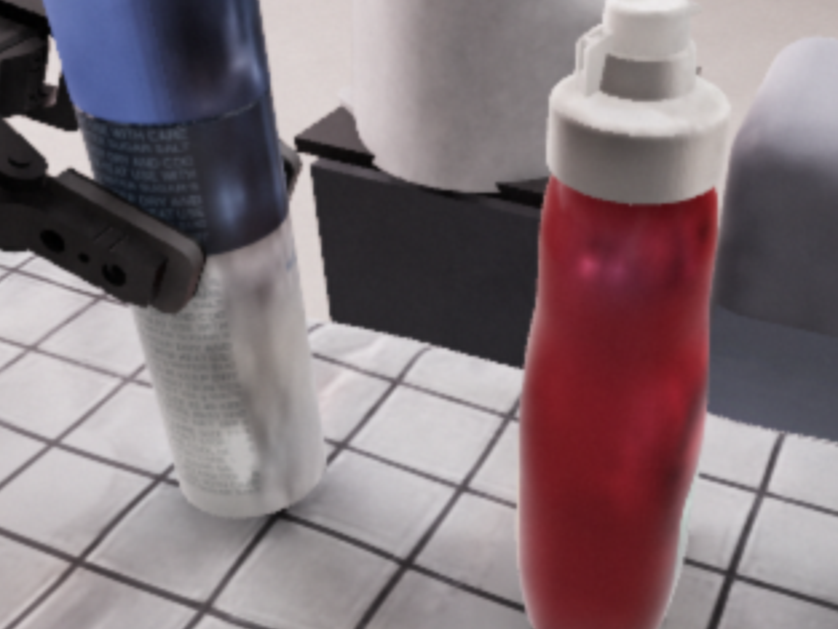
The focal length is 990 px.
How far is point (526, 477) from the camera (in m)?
0.249
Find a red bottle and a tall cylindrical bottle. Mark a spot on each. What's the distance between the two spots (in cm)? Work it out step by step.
Red bottle: pixel (614, 325), depth ≈ 21.6 cm
Tall cylindrical bottle: pixel (244, 413), depth ≈ 28.2 cm
Gap across the image ≈ 10.4 cm
Depth gap = 28.2 - 21.6 = 6.6 cm
Total distance = √(gap across the image² + depth gap²) = √(10.4² + 6.6²) = 12.3 cm
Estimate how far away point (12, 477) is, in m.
0.336
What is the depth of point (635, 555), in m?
0.247
